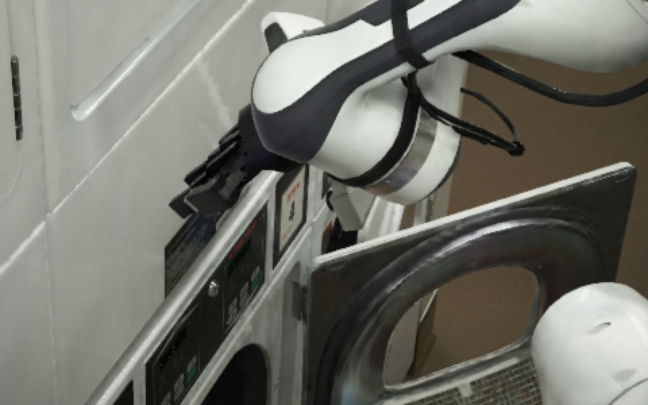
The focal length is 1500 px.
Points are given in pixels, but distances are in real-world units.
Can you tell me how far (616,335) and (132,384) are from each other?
2.260ft

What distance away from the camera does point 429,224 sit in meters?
2.15

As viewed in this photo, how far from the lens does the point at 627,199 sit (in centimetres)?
233.7

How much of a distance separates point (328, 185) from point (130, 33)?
30.91 inches

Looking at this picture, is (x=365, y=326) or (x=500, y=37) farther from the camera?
(x=365, y=326)

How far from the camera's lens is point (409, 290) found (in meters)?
2.20

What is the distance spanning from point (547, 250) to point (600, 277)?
119 mm

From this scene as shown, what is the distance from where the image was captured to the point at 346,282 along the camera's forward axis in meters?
2.12

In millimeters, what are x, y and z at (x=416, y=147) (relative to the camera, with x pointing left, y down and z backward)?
(-72, -43, -1169)

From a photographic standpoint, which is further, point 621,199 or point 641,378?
point 621,199

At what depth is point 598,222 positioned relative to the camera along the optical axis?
91.84 inches

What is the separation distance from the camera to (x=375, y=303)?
2139 mm

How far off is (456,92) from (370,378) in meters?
1.13

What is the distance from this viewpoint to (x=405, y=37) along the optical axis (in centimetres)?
107.1

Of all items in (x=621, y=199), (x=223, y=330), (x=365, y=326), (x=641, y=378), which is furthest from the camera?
(x=621, y=199)

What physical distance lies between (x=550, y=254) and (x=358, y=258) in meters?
0.38

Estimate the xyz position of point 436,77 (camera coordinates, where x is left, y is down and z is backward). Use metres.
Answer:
(-0.089, -0.099, -1.187)

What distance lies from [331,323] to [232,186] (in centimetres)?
84.2

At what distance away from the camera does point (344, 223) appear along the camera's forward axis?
1313mm

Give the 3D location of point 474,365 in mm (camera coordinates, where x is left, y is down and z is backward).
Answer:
(-241, 260, -2393)

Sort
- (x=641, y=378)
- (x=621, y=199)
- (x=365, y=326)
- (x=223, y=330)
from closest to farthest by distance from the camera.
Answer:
(x=641, y=378)
(x=223, y=330)
(x=365, y=326)
(x=621, y=199)

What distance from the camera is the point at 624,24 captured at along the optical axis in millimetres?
1023

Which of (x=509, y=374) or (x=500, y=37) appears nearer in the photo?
(x=500, y=37)
